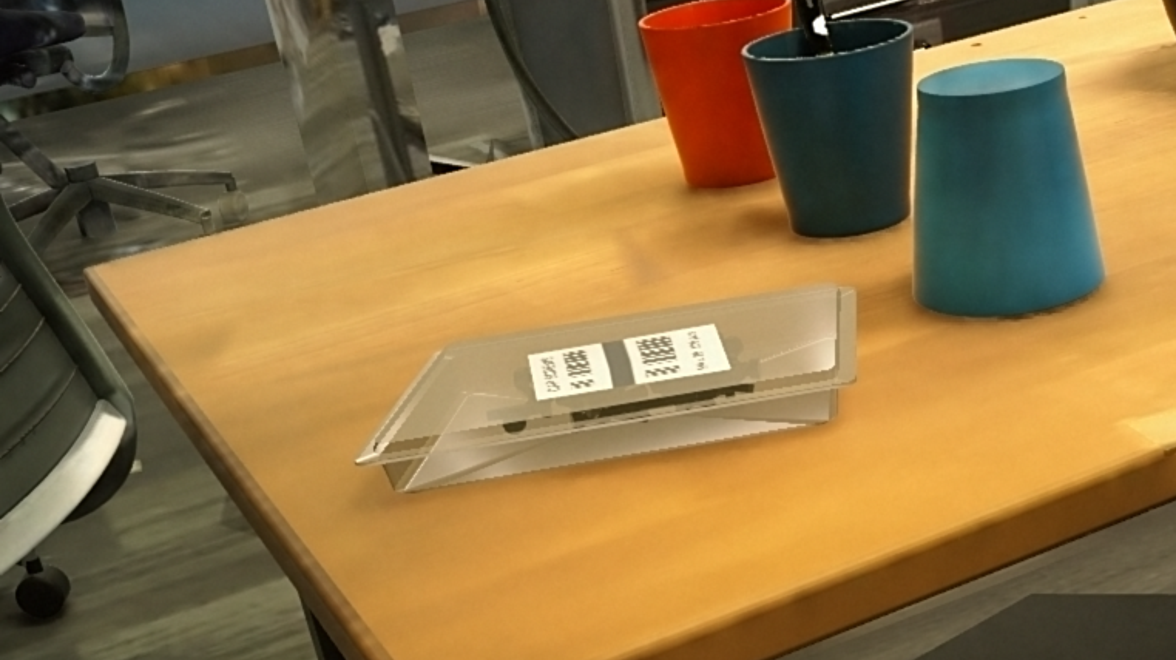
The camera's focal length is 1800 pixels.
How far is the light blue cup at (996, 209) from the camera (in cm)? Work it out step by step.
Real span ~ 10.2 cm
Edge pixels: (972, 63), (1014, 314)
Apparent span = sqrt((1014 - 972)**2 + (314 - 63)**2) = 254 px
Depth = focal length * real span / apparent span = 1800 * 10.2 / 254 = 72.3 cm
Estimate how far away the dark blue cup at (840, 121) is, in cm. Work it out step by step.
Real span ~ 8.3 cm
Edge pixels: (829, 55), (859, 235)
Apparent span = sqrt((859 - 829)**2 + (235 - 55)**2) = 182 px
Depth = focal length * real span / apparent span = 1800 * 8.3 / 182 = 82.1 cm
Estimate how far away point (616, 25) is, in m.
2.188
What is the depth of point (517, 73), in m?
2.175
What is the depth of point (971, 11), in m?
2.410
